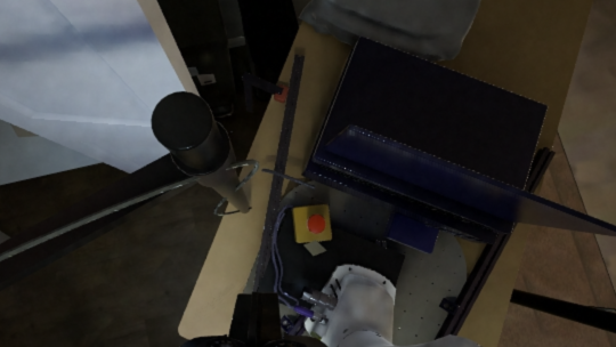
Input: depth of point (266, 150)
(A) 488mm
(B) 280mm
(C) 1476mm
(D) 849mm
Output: D
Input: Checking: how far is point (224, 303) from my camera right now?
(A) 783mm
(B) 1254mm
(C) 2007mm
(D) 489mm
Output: A
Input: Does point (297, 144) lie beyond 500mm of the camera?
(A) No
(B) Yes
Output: B
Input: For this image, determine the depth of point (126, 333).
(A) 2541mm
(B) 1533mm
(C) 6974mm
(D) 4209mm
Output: B
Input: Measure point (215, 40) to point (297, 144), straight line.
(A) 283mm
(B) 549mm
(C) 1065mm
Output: B
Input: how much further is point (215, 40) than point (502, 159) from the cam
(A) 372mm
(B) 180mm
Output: A
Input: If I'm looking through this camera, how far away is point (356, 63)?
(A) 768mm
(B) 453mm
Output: A
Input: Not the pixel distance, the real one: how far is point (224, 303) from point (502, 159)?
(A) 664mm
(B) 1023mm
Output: A
